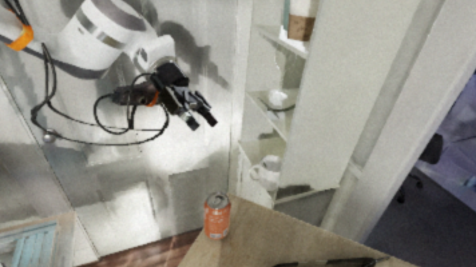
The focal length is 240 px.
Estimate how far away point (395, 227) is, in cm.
186.5
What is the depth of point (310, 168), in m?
0.82
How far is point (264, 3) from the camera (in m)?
0.79
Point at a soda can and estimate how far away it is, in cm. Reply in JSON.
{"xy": [221, 219], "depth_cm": 56.3}
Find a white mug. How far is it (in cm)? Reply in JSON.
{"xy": [269, 176], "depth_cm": 81.0}
